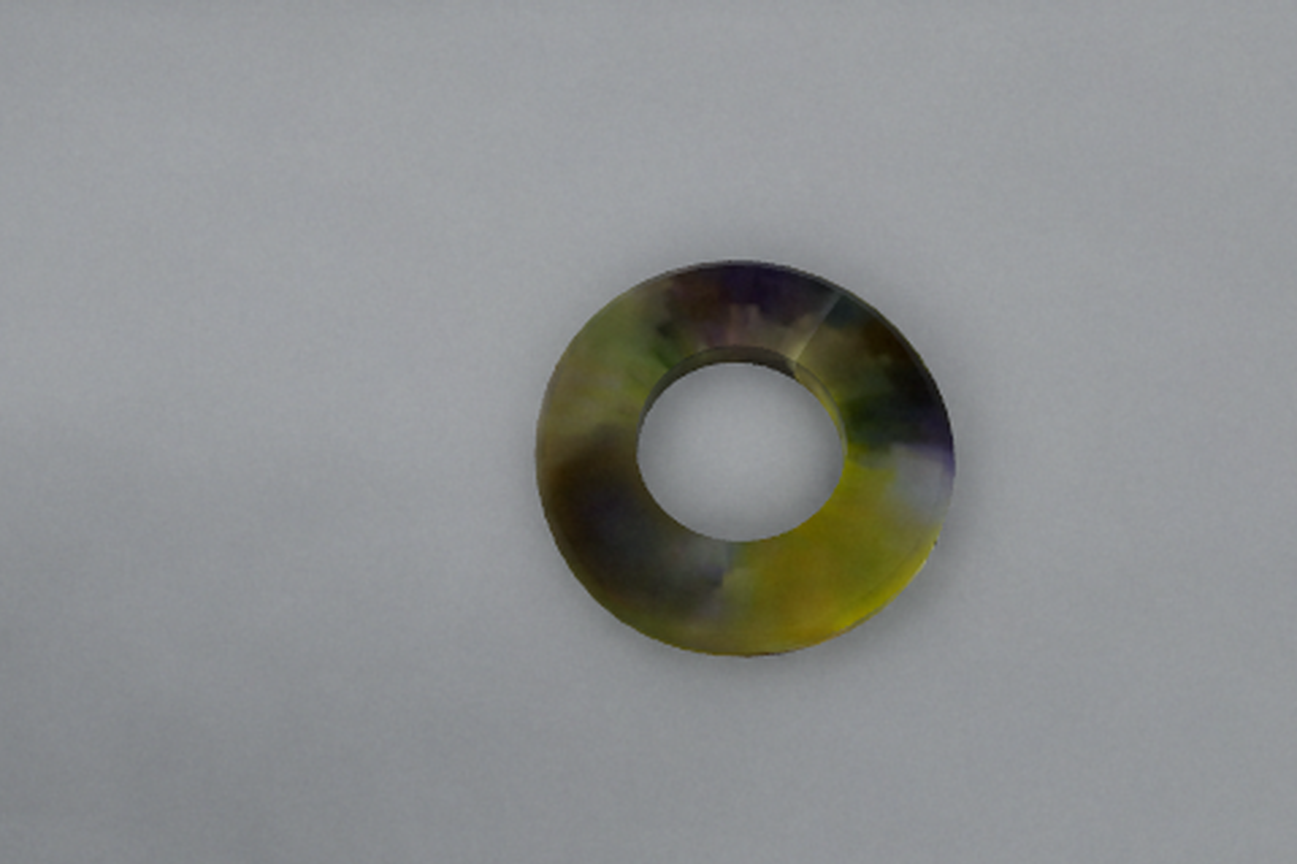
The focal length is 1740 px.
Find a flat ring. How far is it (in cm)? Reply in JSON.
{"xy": [897, 467], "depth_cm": 14.7}
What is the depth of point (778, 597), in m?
0.146
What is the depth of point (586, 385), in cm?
15.5
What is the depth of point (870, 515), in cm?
14.7
